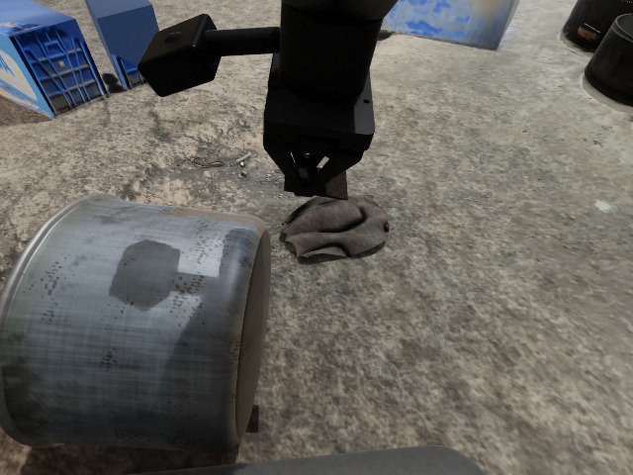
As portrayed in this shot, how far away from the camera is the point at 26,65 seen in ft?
2.549

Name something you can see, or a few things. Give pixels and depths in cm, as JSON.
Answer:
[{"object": "grey brown rag", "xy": [348, 231], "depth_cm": 62.6}, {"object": "metal cylinder", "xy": [194, 293], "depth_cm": 27.2}]

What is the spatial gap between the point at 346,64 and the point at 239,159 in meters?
0.641

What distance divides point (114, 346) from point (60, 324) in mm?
43

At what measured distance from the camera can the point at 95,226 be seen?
29.8cm

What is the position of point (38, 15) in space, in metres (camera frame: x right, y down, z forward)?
(-0.668, -0.532, 0.836)

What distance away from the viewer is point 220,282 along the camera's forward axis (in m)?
0.278

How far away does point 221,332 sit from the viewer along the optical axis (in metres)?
0.263

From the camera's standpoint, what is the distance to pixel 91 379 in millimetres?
258

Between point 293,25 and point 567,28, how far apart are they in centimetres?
160.8

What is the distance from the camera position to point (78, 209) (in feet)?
1.038

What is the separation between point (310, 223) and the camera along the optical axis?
0.619m

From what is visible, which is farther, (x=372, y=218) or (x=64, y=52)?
(x=64, y=52)

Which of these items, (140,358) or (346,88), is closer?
(346,88)

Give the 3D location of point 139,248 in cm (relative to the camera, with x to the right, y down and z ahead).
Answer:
(-14.5, 0.9, 28.7)

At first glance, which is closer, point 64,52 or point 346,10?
point 346,10

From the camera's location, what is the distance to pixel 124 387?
0.854 ft

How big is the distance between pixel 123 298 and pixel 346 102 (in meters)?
0.216
